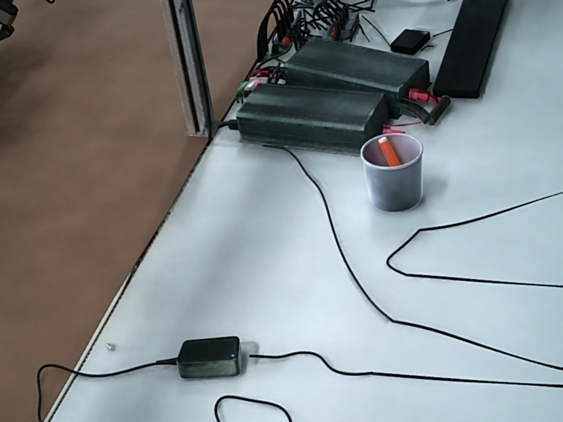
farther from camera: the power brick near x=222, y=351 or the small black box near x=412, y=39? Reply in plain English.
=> The farther one is the small black box.
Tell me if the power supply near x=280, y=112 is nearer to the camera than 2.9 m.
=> Yes
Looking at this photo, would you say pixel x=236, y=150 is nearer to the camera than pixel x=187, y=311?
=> No
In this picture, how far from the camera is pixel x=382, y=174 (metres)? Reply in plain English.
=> Its depth is about 2.01 m.
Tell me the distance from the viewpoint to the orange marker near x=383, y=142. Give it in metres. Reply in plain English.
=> Estimated at 2.06 m.
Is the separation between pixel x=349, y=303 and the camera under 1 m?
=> No
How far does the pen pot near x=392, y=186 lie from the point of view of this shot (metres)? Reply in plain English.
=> Approximately 2.02 m.
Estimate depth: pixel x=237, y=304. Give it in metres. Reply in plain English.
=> Its depth is about 1.92 m.
